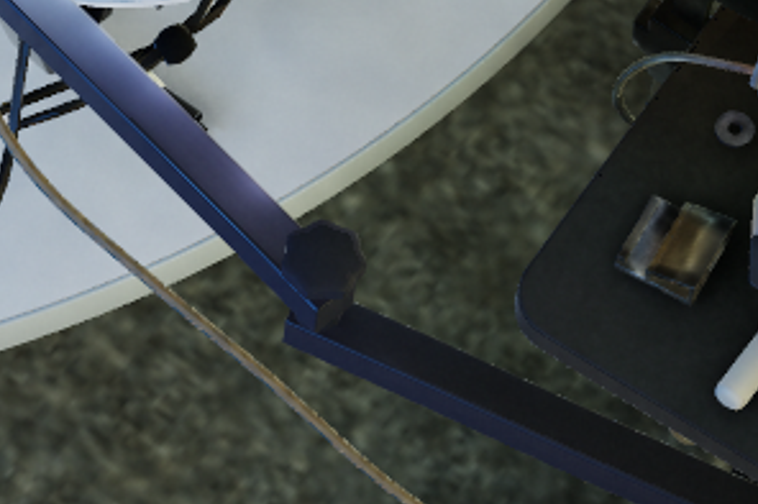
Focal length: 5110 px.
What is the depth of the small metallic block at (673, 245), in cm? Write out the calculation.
True span: about 4.5 cm
Edge pixels: (653, 286), (695, 204)
Span in the image = sqrt((695 - 653)^2 + (286 - 204)^2) = 92 px
Distance from the camera = focal length * true span / span in the image = 5110 * 4.5 / 92 = 249.9 cm
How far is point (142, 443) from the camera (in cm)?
321.0
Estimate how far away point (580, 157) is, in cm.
330.6
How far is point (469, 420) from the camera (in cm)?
196.1
